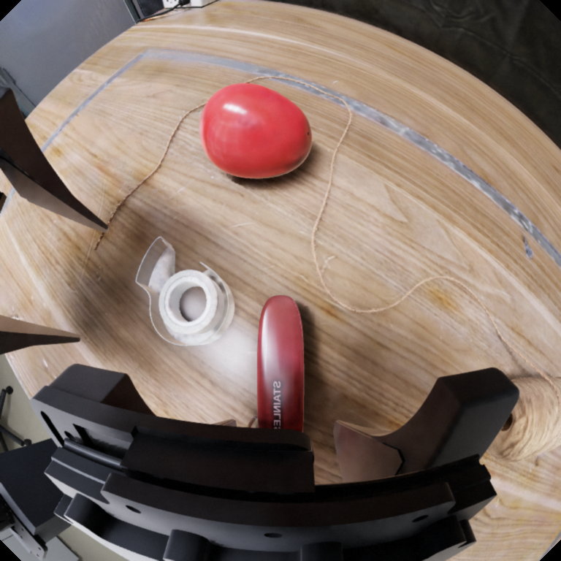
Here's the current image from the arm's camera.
[request] Where along the depth axis is the red rounded toy seen at (261, 133), counting from the camera, in centimetres? Leave out the unit.
[reply] 15.4
[request] From this vantage point, how far off is the tape roll seen at (158, 275), in centimetres? Leave out the unit.
[reply] 19.4
[request] quick q: the surface at (66, 424) farther from cam than the surface at (186, 10)?
[reply] no
[request] Give me the depth of the red swiss knife seen at (276, 396). (in centimetres) Leave out the unit.
[reply] 14.5
[request] Tell me how far into the scene the surface at (513, 234) sits, measured from the camera. (in centimetres) Leave out the unit.
[reply] 19.4
[request] Depth estimate for the surface at (224, 166), please. (in centimetres) Leave out the unit.
[reply] 17.9
[request] please estimate depth for the surface at (334, 356)
(in centimetres) Leave out the unit.
[reply] 17.8
[request] What distance separates the surface at (247, 196) from the camera, in centimetres? Leave out the unit.
[reply] 20.8
